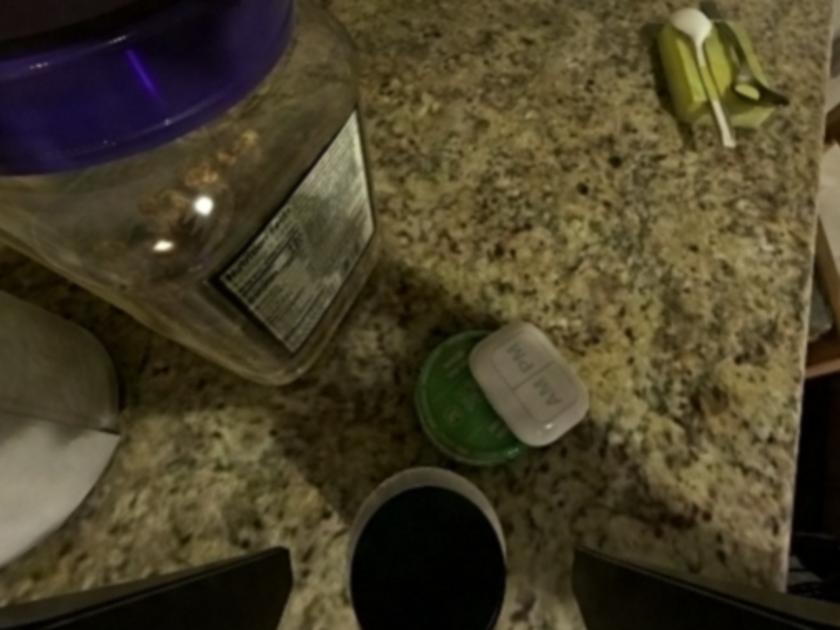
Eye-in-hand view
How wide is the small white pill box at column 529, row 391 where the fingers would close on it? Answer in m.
0.058 m
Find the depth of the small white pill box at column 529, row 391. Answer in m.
0.183 m
